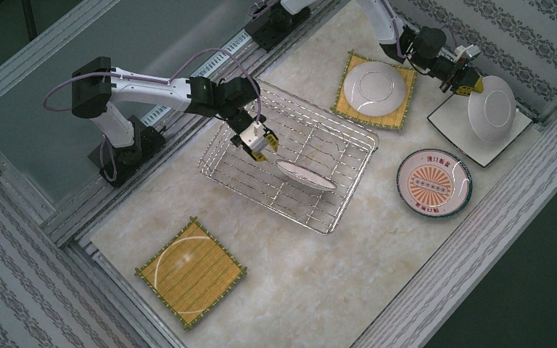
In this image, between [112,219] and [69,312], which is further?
[112,219]

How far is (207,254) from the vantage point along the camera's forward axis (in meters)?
1.445

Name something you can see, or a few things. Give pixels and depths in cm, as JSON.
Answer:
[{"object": "white patterned plate", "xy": [443, 181], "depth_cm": 148.6}, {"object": "silver wire dish rack", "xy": [233, 189], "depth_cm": 140.7}, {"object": "yellow plate", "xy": [200, 269], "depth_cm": 143.6}]

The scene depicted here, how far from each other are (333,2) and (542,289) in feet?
4.565

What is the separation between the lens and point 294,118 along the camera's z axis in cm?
158.4

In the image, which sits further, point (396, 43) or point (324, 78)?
point (324, 78)

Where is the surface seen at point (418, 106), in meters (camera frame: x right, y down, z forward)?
(0.410, -0.198, 1.581)

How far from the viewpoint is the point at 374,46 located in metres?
1.656

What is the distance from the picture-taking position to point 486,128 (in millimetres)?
1423

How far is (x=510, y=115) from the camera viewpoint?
145.7 cm

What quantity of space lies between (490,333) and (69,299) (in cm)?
162.4

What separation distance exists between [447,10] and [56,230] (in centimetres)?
127.8

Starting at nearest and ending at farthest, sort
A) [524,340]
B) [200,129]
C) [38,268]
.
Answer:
[38,268] < [200,129] < [524,340]

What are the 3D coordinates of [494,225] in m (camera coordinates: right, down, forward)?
(0.286, 0.069, 0.718)

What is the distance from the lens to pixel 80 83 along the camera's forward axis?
3.825 feet

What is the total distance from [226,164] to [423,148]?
1.839 feet

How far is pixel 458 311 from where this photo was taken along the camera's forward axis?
6.987ft

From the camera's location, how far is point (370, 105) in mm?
1555
